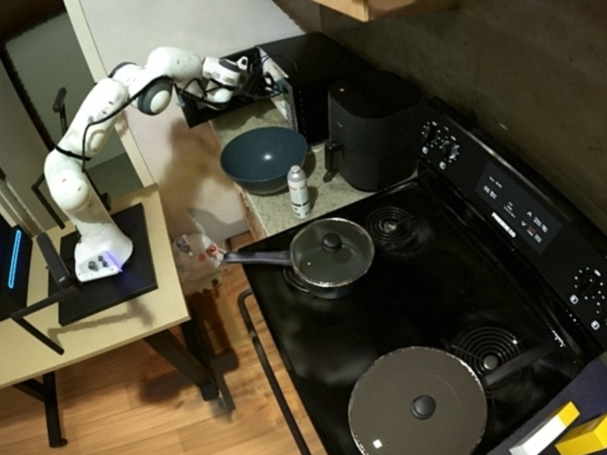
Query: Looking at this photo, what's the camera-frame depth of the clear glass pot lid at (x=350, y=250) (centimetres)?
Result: 81.9 centimeters
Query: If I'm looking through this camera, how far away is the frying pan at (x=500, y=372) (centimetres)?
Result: 63.3 centimeters
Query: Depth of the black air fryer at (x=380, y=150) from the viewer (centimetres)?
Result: 104.0 centimeters
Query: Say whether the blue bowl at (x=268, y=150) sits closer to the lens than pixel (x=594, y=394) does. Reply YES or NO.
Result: NO
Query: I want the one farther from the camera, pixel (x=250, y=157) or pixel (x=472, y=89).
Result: pixel (x=250, y=157)
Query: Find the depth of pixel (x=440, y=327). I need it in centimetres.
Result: 79.6 centimeters
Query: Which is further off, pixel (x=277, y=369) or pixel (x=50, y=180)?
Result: pixel (x=277, y=369)
